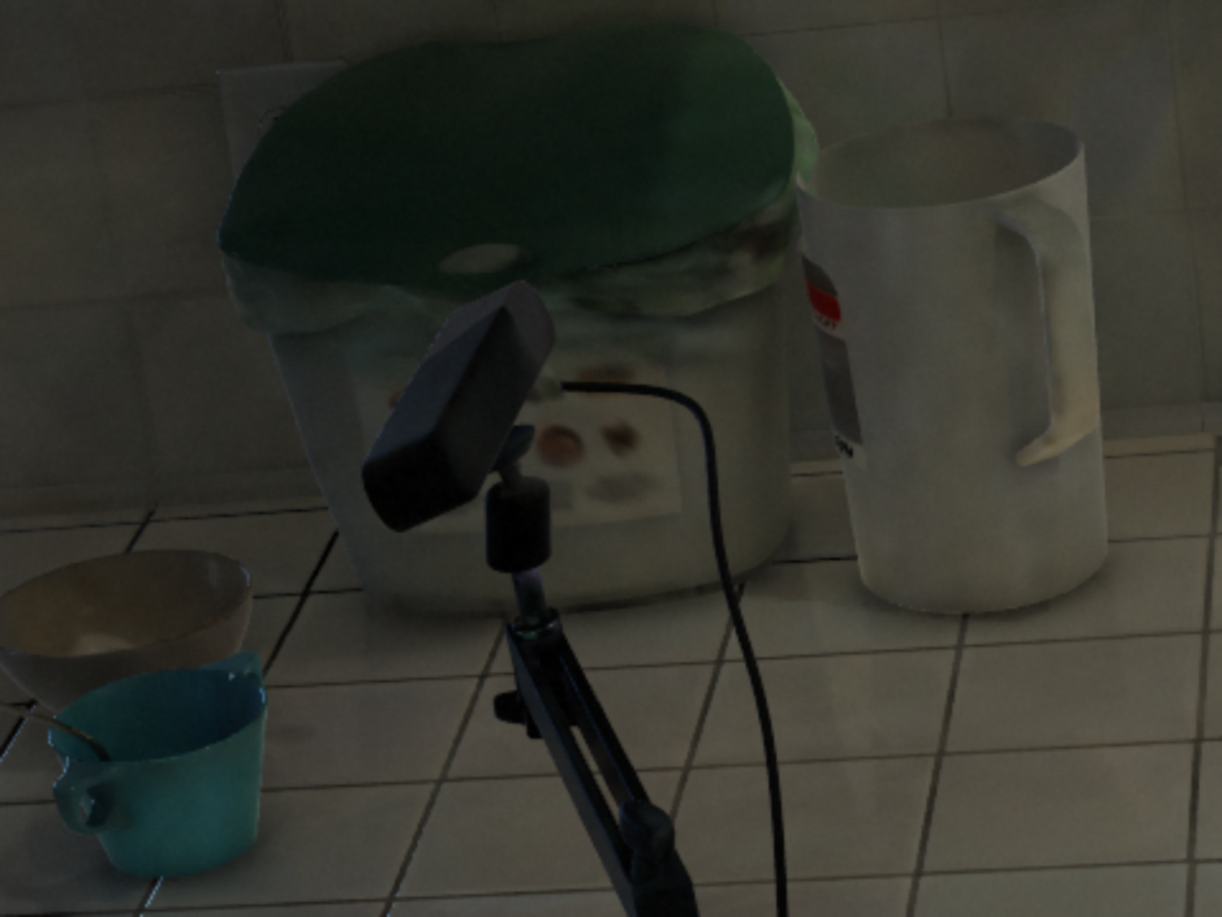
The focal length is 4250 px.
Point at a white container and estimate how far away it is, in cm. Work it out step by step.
Position in the image: (948, 378)
Edge pixels: (935, 120), (979, 610)
Size in pixels = √((979 - 935)² + (610 - 120)²) = 492 px
Actual size ≈ 23.8 cm
Depth = focal length × actual size / size in pixels = 4250 × 23.8 / 492 = 205.6 cm
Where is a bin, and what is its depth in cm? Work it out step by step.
Position in the image: (449, 136)
Edge pixels: (231, 190), (794, 129)
Size in pixels = √((794 - 231)² + (190 - 129)²) = 566 px
Actual size ≈ 27.6 cm
Depth = focal length × actual size / size in pixels = 4250 × 27.6 / 566 = 207.2 cm
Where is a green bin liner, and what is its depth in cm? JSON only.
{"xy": [691, 284], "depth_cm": 197.0}
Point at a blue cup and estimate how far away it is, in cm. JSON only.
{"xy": [202, 752], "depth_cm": 182.3}
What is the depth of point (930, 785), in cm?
183.1
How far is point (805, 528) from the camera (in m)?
2.117
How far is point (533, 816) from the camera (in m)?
1.861
